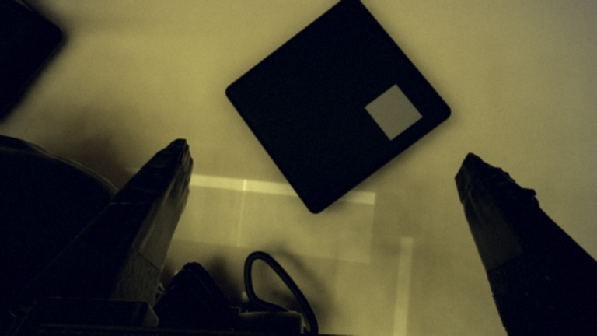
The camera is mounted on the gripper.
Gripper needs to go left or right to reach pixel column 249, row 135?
Left.

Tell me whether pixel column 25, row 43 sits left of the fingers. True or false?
True.

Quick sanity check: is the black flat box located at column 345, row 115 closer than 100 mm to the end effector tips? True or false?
True.

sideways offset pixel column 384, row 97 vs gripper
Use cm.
3.7 cm right.

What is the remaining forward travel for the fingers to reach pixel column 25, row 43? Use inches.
4.1 in.

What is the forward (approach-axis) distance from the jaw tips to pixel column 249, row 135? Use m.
0.069 m.

